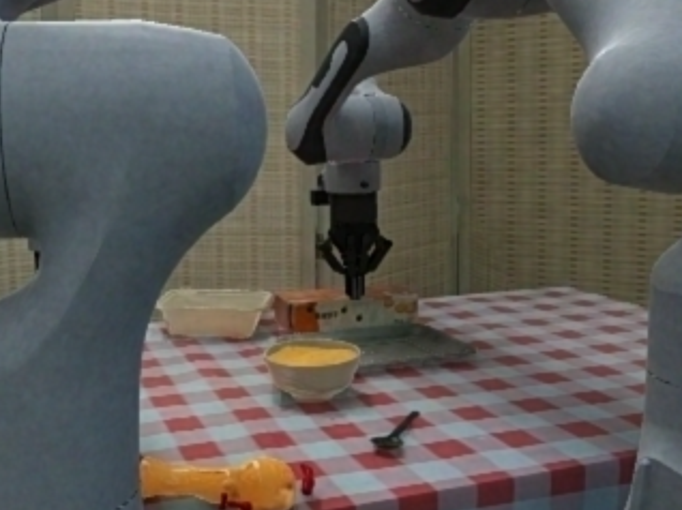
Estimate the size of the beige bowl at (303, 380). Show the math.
Actual span ≈ 10.3 cm
Edge pixels: (268, 370), (355, 370)
Apparent span = 355 − 268 = 87 px
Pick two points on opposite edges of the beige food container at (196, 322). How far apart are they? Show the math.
Actual span ≈ 16.1 cm
Edge pixels: (160, 310), (261, 314)
Apparent span = √((261 − 160)² + (314 − 310)²) = 101 px
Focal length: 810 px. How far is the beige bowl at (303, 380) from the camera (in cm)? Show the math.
Depth = focal length × actual span ÷ apparent span = 810 × 10.3 ÷ 87 = 95.9 cm
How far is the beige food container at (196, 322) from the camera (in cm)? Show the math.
Depth = focal length × actual span ÷ apparent span = 810 × 16.1 ÷ 101 = 129.1 cm
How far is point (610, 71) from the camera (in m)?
0.531
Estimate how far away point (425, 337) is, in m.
1.238
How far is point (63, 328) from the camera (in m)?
0.379
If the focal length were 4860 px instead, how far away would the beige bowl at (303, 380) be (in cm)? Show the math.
Depth = focal length × actual span ÷ apparent span = 4860 × 10.3 ÷ 87 = 575.4 cm
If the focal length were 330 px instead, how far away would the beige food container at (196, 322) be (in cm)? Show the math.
Depth = focal length × actual span ÷ apparent span = 330 × 16.1 ÷ 101 = 52.6 cm
